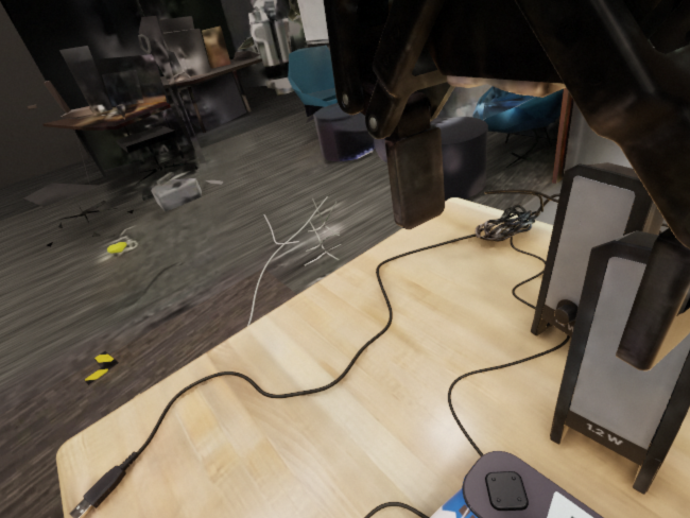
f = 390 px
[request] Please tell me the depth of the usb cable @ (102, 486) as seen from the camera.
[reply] ~0.330 metres
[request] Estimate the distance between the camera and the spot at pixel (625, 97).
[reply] ~0.060 metres
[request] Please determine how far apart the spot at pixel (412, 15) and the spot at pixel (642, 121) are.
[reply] ~0.058 metres
